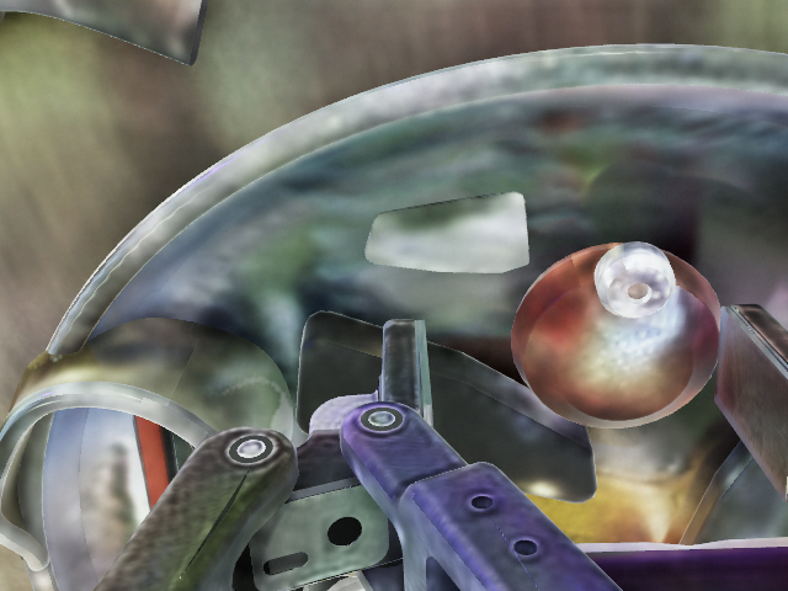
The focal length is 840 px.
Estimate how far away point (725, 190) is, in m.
0.178
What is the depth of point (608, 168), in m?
0.176
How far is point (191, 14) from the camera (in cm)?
16.0
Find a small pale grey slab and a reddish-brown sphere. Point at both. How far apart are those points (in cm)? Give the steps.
Small pale grey slab: at (501, 245), depth ≈ 19.1 cm
Reddish-brown sphere: at (589, 329), depth ≈ 17.4 cm
Difference across the image ≈ 2.4 cm
Depth difference = 19.1 − 17.4 = 1.7 cm
Distance = √(difference across the image² + depth difference²) = √(2.4² + 1.7²) = 2.9 cm
